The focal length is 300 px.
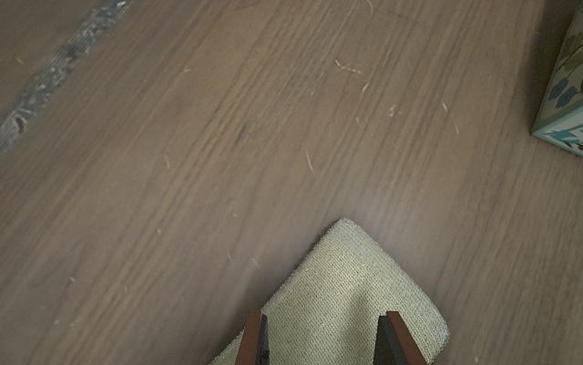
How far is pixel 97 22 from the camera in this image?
218 millimetres

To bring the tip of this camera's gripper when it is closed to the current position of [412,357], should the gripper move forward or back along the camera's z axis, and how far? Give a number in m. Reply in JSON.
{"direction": "back", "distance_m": 0.022}

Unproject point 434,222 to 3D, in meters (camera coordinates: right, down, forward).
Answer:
(0.084, 0.023, 0.177)

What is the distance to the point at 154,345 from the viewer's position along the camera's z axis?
0.525ft

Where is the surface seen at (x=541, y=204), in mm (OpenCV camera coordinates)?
(150, 13, 180)

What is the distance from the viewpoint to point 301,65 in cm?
20.7

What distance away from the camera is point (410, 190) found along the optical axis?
0.599ft

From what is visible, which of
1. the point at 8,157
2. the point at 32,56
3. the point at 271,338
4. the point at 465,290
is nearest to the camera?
the point at 271,338

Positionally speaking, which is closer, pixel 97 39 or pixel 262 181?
pixel 262 181

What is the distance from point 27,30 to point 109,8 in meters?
0.059

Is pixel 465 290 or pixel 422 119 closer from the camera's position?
pixel 465 290

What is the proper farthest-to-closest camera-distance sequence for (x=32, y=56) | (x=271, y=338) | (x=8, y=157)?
(x=32, y=56)
(x=8, y=157)
(x=271, y=338)

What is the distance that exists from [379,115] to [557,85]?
0.110 metres

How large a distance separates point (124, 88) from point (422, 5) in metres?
0.220

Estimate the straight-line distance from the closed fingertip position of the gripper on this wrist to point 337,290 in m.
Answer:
0.035

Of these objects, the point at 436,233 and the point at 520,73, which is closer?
the point at 436,233

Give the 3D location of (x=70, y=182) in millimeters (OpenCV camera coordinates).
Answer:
(-136, 0, 185)

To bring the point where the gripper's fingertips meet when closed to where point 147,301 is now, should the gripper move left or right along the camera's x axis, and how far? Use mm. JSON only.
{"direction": "left", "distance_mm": 91}

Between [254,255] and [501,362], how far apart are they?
14.2 centimetres

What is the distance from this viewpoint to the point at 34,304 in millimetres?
166

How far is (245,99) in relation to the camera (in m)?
0.200

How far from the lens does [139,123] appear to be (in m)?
0.195

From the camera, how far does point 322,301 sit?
0.145 meters

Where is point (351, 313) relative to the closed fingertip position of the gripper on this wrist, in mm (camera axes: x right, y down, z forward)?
(16, 2, 29)

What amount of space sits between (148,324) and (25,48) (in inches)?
8.21

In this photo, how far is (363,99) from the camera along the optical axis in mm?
199

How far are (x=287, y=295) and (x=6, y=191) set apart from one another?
0.598 ft
